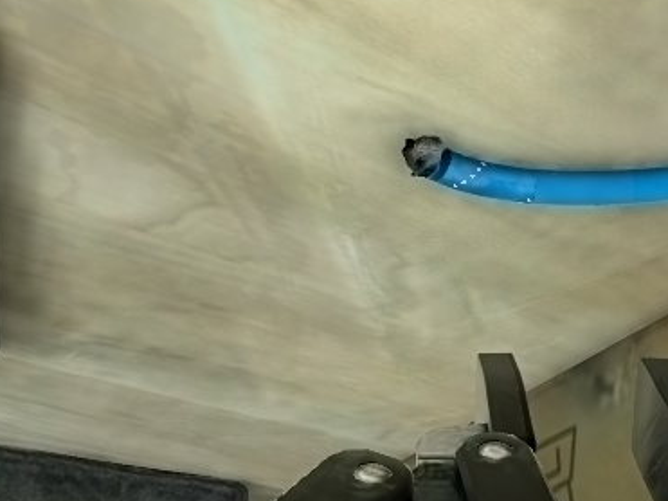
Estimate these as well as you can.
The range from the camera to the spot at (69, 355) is 40.8cm.
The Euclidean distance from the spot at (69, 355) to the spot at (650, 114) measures 28.5cm.
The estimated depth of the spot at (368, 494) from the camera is 11.3cm.
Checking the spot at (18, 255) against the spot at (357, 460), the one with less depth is the spot at (357, 460).
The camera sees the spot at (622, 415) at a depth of 37.4cm.
